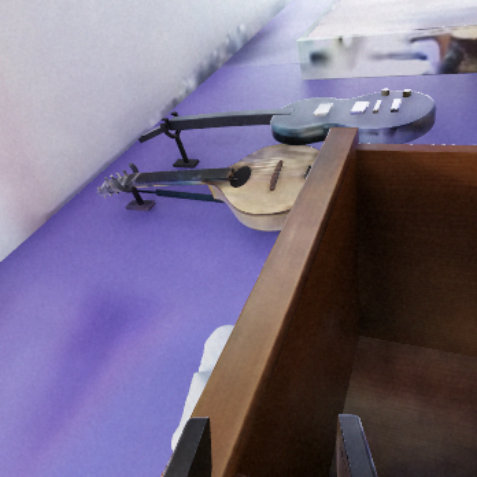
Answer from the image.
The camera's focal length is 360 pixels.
(1) How far does the surface at column 226, row 457 sit from the gripper fingertips?
Solution: approximately 92 mm
(2) Is the surface at column 461, row 176 sitting left or right of the fingertips?
Solution: right
(3) What's the sideways correction so the jaws line up with the surface at column 255, row 413?
Solution: 15 mm left
(4) For alignment with the surface at column 461, row 176, how much vertical motion in the tool frame does the gripper need?
Solution: 105 mm up
(5) What's the approach distance from the fingertips to the surface at column 461, row 176?
Solution: approximately 304 mm
(6) In the direction the gripper is pointing, how far off is the surface at column 255, row 413?
Solution: approximately 95 mm
